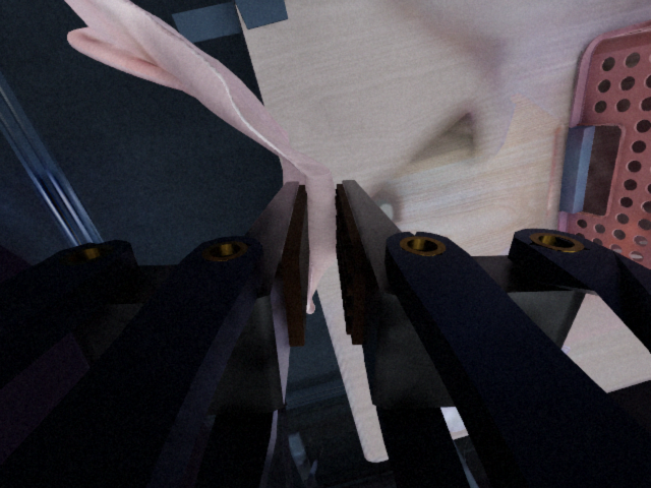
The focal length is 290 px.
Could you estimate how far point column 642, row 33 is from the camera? 199 mm.
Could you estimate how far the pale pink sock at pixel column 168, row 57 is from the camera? 81 mm.
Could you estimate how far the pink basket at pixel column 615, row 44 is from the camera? 211 mm.
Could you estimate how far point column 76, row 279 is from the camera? 33 mm.
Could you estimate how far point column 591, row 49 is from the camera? 225 mm.
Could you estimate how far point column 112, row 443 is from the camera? 16 mm.
